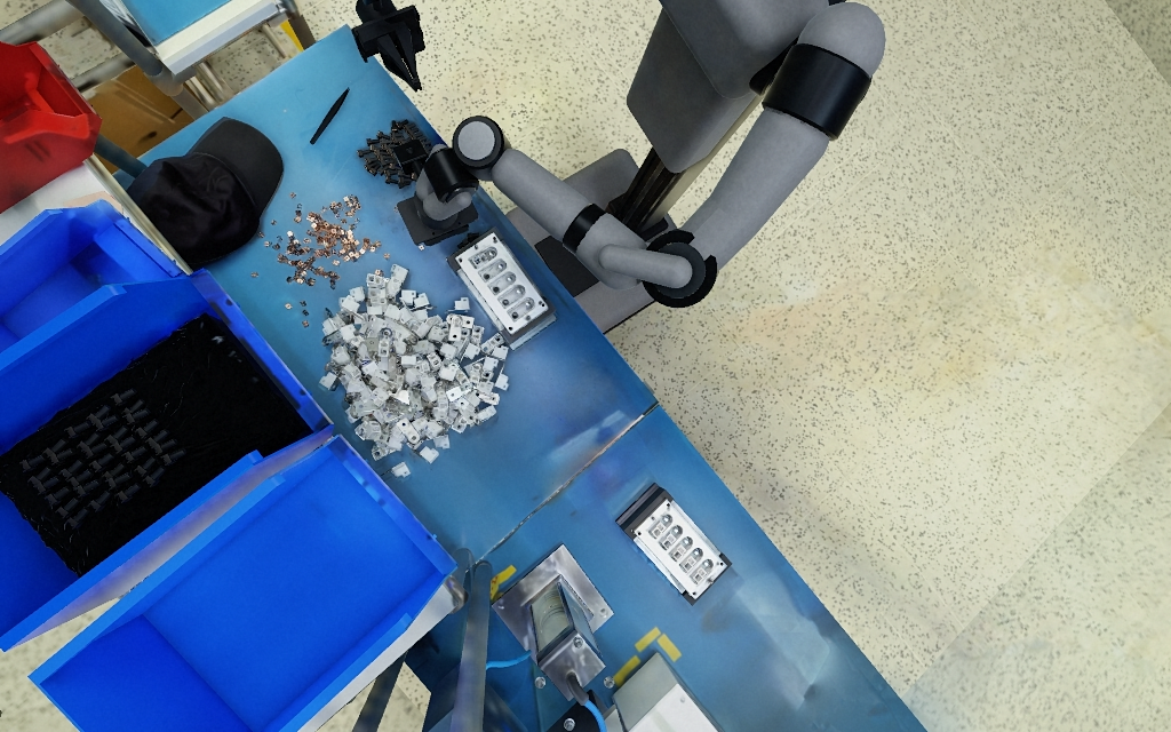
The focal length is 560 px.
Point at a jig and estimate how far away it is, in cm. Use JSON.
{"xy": [631, 516], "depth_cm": 99.0}
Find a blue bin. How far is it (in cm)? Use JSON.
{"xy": [287, 569], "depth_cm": 68.6}
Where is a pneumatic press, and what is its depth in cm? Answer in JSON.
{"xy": [562, 611], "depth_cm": 82.0}
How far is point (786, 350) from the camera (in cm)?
201.8
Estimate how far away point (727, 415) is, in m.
1.966
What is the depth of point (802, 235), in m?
2.063
